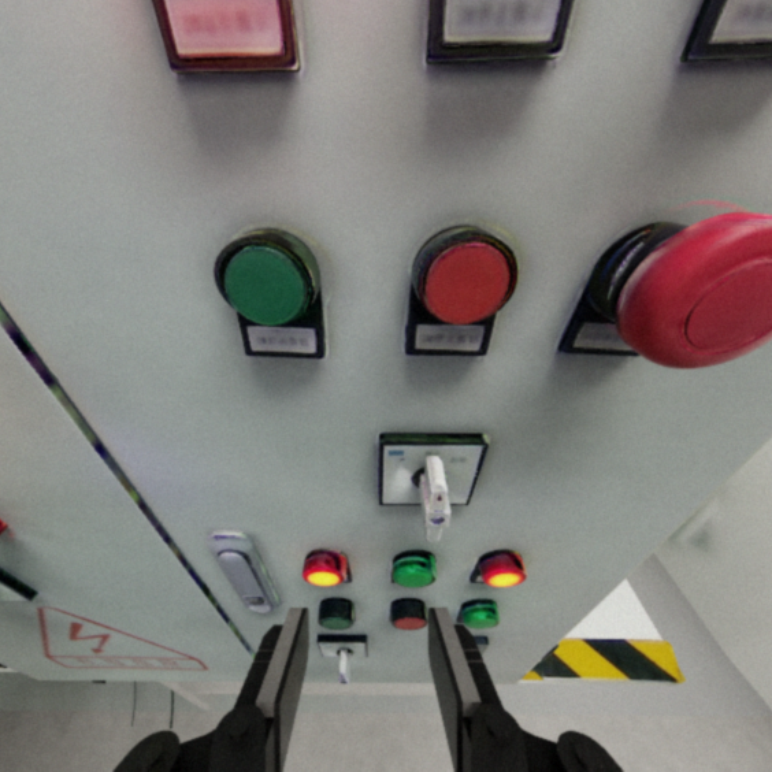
gripper tip distance to the spot at x=56, y=607: 34.7 centimetres
the spot at x=680, y=497 offset from the jaw tips along pointing direction: 6.5 centimetres
forward end effector travel left to the spot at x=550, y=505: 7.0 centimetres
planar fingertip move to the spot at x=550, y=505: 11.0 centimetres right, 2.1 centimetres up
TCP correction for the spot at x=680, y=497: 18.2 centimetres right, 2.8 centimetres up
